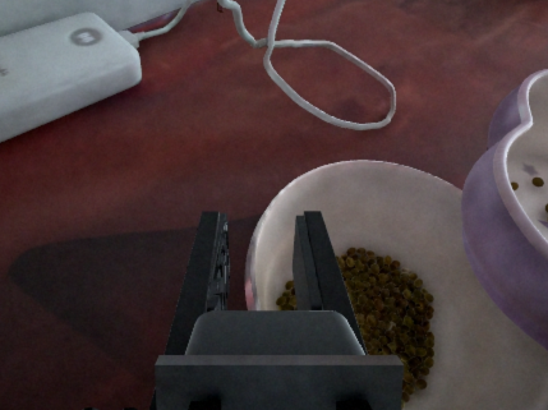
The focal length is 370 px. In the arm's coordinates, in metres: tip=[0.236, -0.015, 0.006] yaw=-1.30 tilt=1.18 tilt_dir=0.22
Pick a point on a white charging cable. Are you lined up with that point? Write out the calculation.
White charging cable: pixel (233, 7)
Spot straight below the gripper: (258, 251)
Error right in the picture: about -0.018 m
Error up in the picture: about 0.097 m
Picture right, in the arm's axes = (cos(yaw), sin(yaw)) = (cos(-1.30), sin(-1.30)) = (0.267, -0.964)
Picture up, in the arm's axes = (-sin(yaw), cos(yaw)) = (0.964, 0.267)
Move = error right * picture right + error up * picture up = -0.018 * (0.267, -0.964) + 0.097 * (0.964, 0.267) = (0.089, 0.043) m
Target = tip + move = (0.236, -0.015) + (0.089, 0.043) = (0.325, 0.028) m
Length of the move = sqrt(0.089^2 + 0.043^2) = 0.099 m
Lined up (within 0.02 m)? 0.099 >= 0.02, so no
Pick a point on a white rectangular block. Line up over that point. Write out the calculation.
White rectangular block: pixel (68, 56)
Spot straight below the gripper: (258, 251)
Error right in the picture: about -0.121 m
Error up in the picture: about 0.145 m
Picture right, in the arm's axes = (cos(yaw), sin(yaw)) = (cos(-1.30), sin(-1.30)) = (0.267, -0.964)
Picture up, in the arm's axes = (-sin(yaw), cos(yaw)) = (0.964, 0.267)
Move = error right * picture right + error up * picture up = -0.121 * (0.267, -0.964) + 0.145 * (0.964, 0.267) = (0.107, 0.155) m
Target = tip + move = (0.236, -0.015) + (0.107, 0.155) = (0.343, 0.140) m
Length of the move = sqrt(0.107^2 + 0.155^2) = 0.188 m
Lined up before the move (within 0.02 m)? 0.188 >= 0.02, so no
